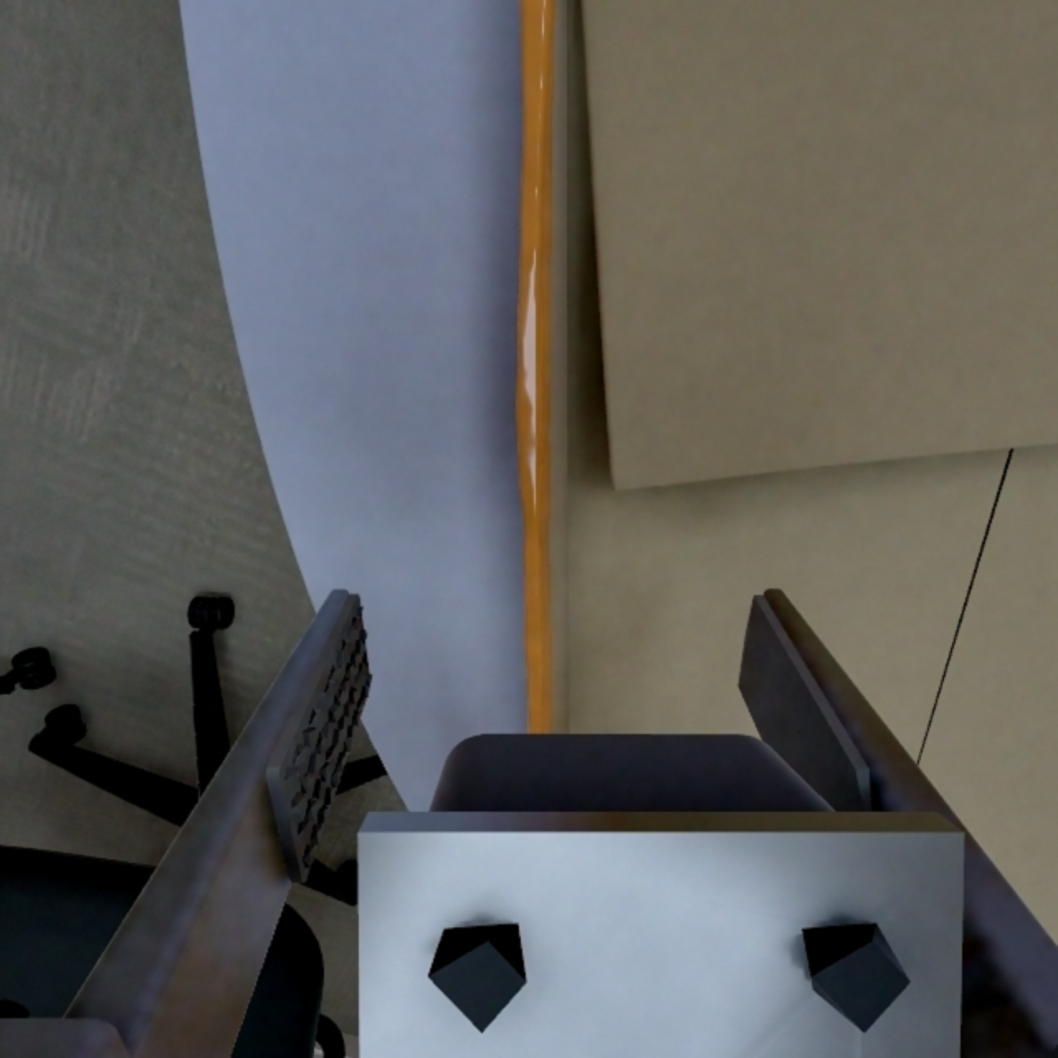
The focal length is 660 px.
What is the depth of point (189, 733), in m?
1.176
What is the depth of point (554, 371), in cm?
15.5
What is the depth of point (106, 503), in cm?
98.5
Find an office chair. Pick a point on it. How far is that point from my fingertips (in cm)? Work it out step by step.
Where the fingertips would meet: pixel (555, 640), depth ≈ 14.4 cm
Office chair: pixel (38, 671), depth ≈ 106.4 cm
Ahead = object depth − fingertip depth = 106.4 − 14.4 = 92.0 cm
Right of the fingertips ≈ -80.0 cm
Down from the fingertips ≈ 20.7 cm
Straight-line distance = √(ahead² + right² + down²) = √(92.0² + (-80.0)² + 20.7²) = 123.7 cm
